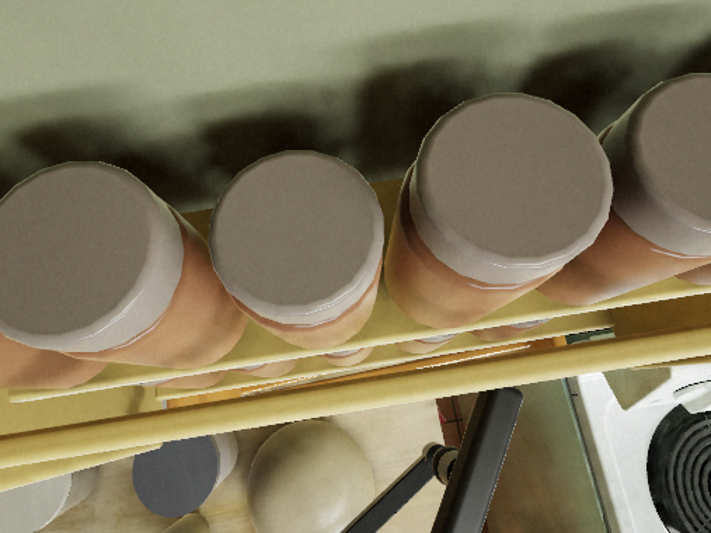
Of the pair point 671,243 and the stove knob at 696,394, the one farther out is the stove knob at 696,394.
The spice jar at 32,310 appears at a camera distance of 3.7 inches.
The camera is separated from point 31,258 by 3.8 inches.
The range from the camera to point 387,237 is 7.6 inches.
A straight line from the stove knob at 696,394 to the spice jar at 32,310 would be 27.8 inches long.
The distance of point 671,243 from point 163,361 is about 5.1 inches.
